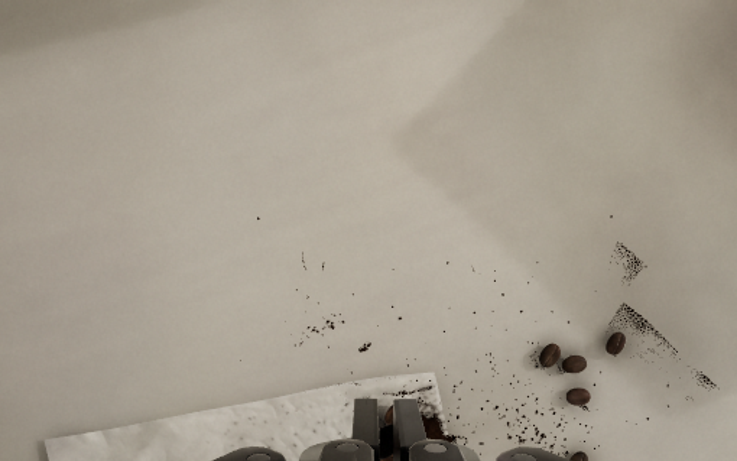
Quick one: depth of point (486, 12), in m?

~0.29 m.

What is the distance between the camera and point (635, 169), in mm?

~297 mm.

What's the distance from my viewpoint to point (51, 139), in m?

~0.30 m.

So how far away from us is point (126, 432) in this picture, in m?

~0.30 m.

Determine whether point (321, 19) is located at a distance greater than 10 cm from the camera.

Yes.

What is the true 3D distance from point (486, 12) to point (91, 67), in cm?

~17 cm.

